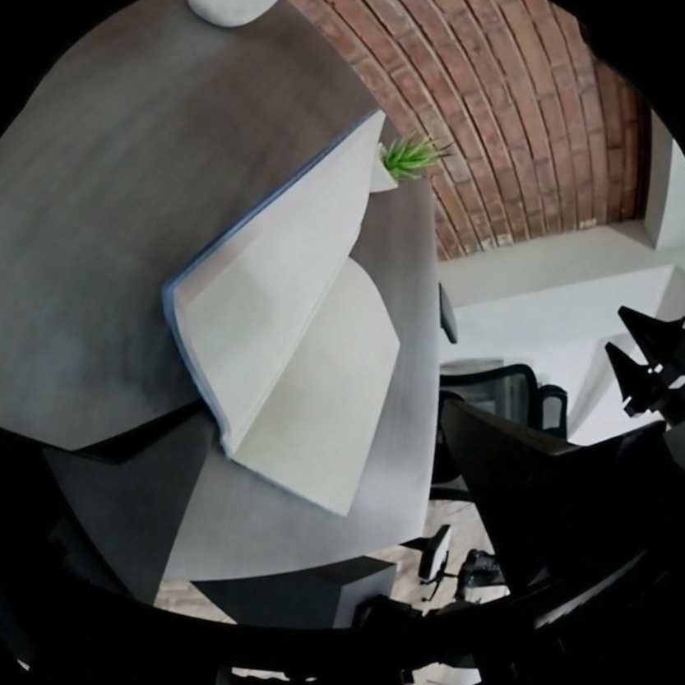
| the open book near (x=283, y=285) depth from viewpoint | 0.105m |
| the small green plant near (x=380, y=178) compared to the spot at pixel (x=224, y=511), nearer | the spot at pixel (x=224, y=511) |
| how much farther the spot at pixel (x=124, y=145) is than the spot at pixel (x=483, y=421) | 0.044m |
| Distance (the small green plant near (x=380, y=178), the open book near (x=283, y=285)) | 0.328m |
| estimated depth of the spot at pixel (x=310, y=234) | 0.119m |
